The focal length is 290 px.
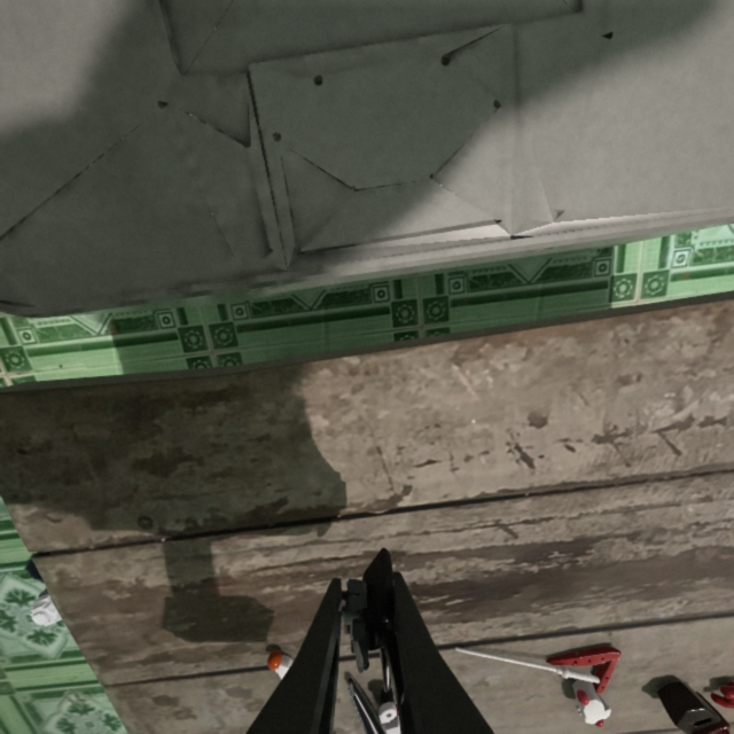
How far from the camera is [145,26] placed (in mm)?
130

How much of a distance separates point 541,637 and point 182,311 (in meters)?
0.49

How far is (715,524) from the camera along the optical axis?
148 millimetres

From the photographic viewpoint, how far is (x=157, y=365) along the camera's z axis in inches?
16.51

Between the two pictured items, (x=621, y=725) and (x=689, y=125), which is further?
(x=621, y=725)

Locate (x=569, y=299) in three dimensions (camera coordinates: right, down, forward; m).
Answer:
(0.284, -0.094, 0.404)

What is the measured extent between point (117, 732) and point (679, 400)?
1.13m

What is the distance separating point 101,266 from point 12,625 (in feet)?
2.76

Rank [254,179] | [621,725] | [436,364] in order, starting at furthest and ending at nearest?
1. [621,725]
2. [254,179]
3. [436,364]

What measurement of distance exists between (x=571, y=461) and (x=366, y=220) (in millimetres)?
157

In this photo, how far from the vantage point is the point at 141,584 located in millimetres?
153

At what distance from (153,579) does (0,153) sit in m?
0.23

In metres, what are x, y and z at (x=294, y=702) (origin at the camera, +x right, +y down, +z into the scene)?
(-0.015, 0.071, 0.061)

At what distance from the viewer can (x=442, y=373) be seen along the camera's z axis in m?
0.13

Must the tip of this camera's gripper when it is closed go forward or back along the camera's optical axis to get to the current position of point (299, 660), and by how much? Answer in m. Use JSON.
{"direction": "back", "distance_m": 0.035}

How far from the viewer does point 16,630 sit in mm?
542

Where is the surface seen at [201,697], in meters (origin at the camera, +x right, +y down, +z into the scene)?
(-0.101, 0.201, 0.174)

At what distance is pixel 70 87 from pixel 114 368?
1.281 feet

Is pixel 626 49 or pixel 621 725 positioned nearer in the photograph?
pixel 626 49

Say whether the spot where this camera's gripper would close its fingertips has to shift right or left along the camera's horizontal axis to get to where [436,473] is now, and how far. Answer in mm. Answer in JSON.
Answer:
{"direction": "right", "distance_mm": 33}

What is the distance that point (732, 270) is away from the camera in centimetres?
39.6

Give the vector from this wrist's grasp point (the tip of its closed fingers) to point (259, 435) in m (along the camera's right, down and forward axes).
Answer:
(-0.049, -0.049, 0.027)

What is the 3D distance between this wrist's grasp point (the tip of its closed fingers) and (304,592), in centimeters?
7.3

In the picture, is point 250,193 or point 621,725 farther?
point 621,725

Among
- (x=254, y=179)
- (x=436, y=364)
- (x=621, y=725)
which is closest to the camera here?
(x=436, y=364)

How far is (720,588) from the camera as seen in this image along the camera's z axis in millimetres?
158

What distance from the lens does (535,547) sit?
150 millimetres
